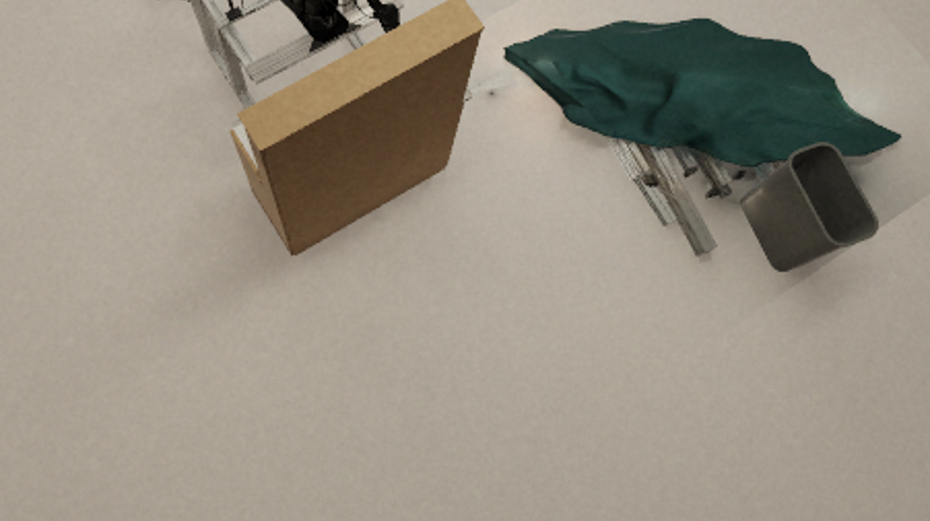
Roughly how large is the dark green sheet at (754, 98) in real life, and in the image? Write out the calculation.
Real size ≈ 141.2 cm
Edges: (509, 45), (886, 127)
Apparent size = √((886 − 509)² + (127 − 45)²) = 386 px
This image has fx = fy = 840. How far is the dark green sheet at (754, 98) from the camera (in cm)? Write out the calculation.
Distance from the camera = focal length × real size ÷ apparent size = 840 × 141.2 ÷ 386 = 307.3 cm
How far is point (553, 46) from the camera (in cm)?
295.0
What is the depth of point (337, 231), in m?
2.84
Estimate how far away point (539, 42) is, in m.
2.95
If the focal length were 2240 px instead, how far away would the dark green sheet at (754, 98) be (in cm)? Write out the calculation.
Distance from the camera = focal length × real size ÷ apparent size = 2240 × 141.2 ÷ 386 = 819.4 cm
